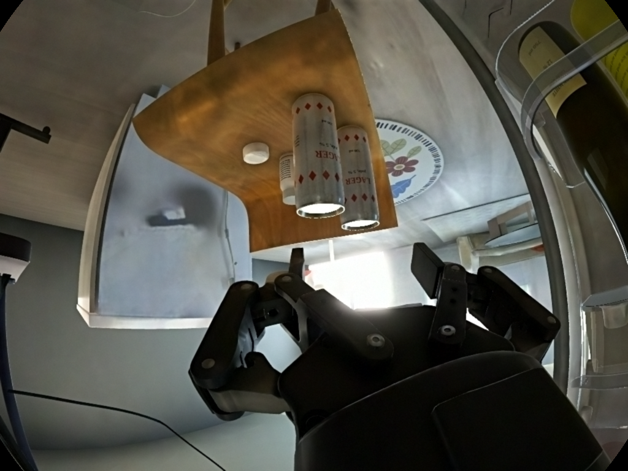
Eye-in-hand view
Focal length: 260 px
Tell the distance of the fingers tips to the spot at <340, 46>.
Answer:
I estimate 22.8 centimetres.
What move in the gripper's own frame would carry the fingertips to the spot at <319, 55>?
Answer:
2.0 centimetres left, 17.8 centimetres up and 13.9 centimetres forward in the gripper frame.
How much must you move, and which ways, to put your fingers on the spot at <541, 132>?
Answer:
27.9 centimetres right, 12.2 centimetres up and 9.9 centimetres forward in the hand's frame.
